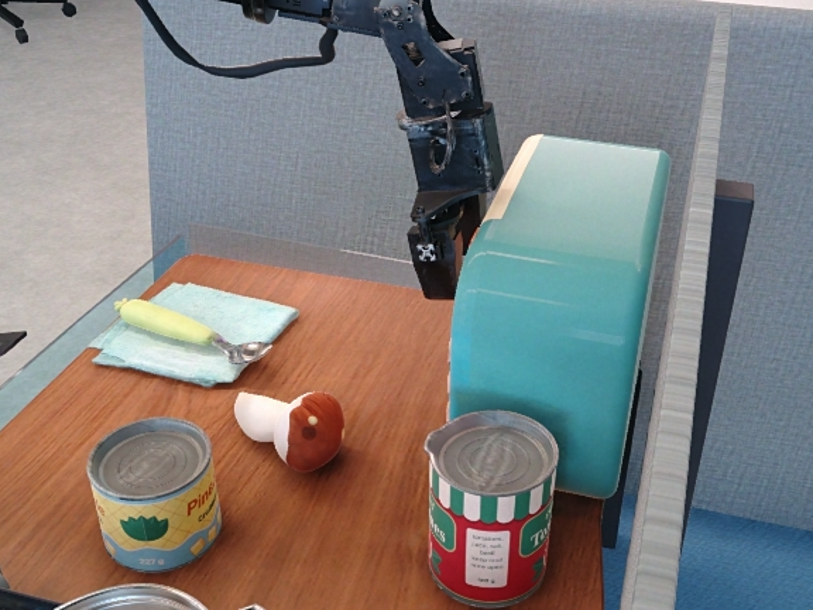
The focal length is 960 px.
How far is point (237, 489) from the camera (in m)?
0.584
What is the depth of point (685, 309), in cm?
29.8
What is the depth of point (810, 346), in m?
0.787
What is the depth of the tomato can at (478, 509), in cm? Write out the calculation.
True size: about 6.4 cm
Endpoints: (429, 512), (551, 506)
Size in the image = sqrt((551 - 429)^2 + (512 - 506)^2) = 122 px
Distance = focal length * true size / size in the image = 960 * 6.4 / 122 = 50.4 cm
